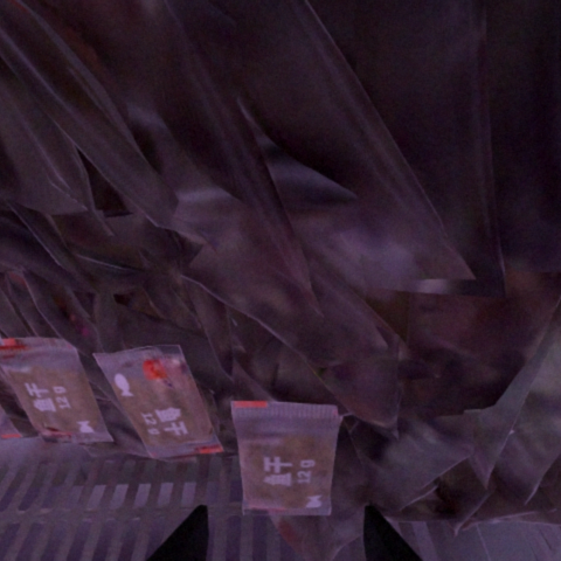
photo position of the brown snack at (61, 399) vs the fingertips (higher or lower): Higher.
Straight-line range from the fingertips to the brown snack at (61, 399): 121 millimetres.
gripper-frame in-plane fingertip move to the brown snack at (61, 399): Left by 107 millimetres, up by 14 millimetres.
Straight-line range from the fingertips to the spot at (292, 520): 56 millimetres.
